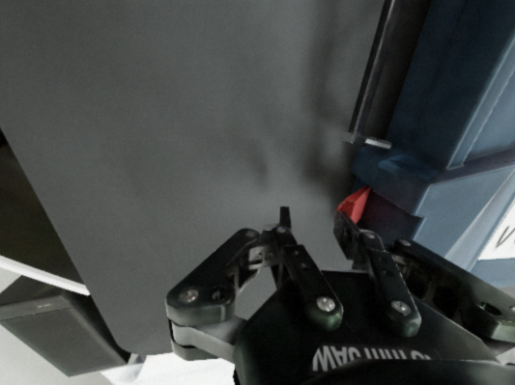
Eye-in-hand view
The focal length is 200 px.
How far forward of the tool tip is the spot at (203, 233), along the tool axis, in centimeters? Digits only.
4.1
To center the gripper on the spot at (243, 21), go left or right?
left
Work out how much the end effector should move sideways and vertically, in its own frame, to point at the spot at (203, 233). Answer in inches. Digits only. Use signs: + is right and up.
(-4.3, -1.5)
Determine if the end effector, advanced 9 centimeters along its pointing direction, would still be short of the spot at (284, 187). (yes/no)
No
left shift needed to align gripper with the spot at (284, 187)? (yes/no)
Yes
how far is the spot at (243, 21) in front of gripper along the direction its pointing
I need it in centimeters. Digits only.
2.1
